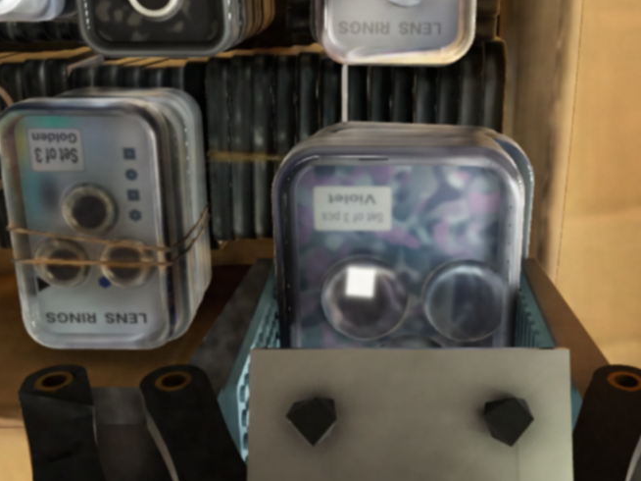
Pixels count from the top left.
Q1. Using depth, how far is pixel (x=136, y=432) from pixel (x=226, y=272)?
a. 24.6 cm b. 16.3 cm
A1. a. 24.6 cm

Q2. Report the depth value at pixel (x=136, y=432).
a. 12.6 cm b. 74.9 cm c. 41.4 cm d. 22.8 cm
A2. a. 12.6 cm

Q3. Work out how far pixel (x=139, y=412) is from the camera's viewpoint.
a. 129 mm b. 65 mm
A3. a. 129 mm

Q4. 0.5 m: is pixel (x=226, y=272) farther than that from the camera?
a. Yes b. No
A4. b. No

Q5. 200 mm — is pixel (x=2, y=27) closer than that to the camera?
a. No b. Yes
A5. a. No

